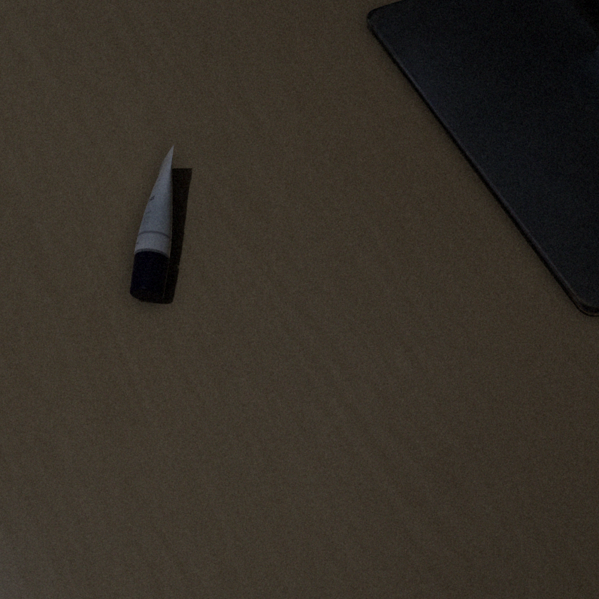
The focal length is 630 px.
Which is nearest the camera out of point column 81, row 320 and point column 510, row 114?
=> point column 81, row 320
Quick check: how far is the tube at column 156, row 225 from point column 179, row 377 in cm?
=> approximately 7.7 centimeters
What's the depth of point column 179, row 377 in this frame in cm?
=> approximately 30.6 centimeters
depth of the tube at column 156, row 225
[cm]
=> approximately 31.5 centimeters
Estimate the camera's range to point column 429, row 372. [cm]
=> approximately 33.0 centimeters
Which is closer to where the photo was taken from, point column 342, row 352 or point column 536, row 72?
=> point column 342, row 352
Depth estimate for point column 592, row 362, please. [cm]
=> approximately 34.9 centimeters
